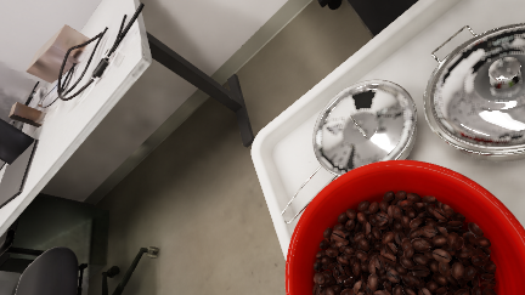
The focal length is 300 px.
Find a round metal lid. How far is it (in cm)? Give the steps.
Position in the image: (346, 122)
Edges: (312, 139), (416, 110)
Size in the image = √((416 − 312)² + (139 − 110)²) = 108 px
True size ≈ 9.8 cm
Distance from the camera = focal length × true size / size in the image = 300 × 9.8 / 108 = 27.2 cm
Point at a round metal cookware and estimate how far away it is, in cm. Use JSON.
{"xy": [481, 105], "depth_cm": 20.0}
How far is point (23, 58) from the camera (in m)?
1.40
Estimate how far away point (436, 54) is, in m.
0.28
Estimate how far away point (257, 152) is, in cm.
35.1
